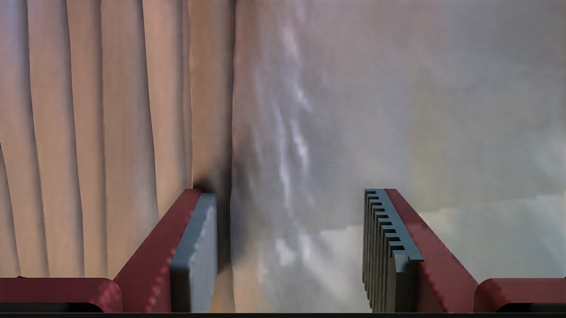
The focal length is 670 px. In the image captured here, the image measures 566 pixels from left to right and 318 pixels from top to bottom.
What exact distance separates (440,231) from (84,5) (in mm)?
102

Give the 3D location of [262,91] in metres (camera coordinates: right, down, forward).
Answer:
(-0.004, -0.013, 0.134)

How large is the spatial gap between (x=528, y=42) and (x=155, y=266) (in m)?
0.13

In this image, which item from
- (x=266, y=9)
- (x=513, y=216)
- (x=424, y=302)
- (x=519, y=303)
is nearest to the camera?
(x=519, y=303)

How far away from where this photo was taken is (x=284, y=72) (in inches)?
5.35

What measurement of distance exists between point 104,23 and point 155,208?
0.04 m

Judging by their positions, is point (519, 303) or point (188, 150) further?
point (188, 150)

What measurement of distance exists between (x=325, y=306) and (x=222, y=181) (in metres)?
0.04

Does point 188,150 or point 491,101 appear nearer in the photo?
point 188,150

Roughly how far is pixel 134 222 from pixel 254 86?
0.139 feet

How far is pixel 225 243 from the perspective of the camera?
0.14m

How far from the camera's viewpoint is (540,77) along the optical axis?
19.1 centimetres

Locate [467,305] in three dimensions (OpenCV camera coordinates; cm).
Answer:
(2.3, 1.8, 8.4)

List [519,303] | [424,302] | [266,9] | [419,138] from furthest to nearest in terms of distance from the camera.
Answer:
1. [419,138]
2. [266,9]
3. [424,302]
4. [519,303]

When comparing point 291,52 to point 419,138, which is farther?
point 419,138

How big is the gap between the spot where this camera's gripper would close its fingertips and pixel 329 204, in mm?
12

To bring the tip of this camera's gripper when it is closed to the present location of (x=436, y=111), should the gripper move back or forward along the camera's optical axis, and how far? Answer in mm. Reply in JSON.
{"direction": "forward", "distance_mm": 27}

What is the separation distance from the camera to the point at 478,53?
173 mm

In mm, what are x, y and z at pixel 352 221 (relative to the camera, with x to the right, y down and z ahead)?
(16, 14, 152)

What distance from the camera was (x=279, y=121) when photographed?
0.448 ft

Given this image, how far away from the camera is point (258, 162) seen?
0.14 metres

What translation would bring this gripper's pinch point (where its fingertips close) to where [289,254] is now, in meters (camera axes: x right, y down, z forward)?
(0.000, 0.005, 0.001)

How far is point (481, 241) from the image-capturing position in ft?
0.59

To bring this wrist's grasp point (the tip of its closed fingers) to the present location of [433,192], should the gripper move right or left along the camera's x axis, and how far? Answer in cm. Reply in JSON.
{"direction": "right", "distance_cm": 3.6}

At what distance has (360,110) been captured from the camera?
0.15m

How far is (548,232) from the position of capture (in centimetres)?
19.4
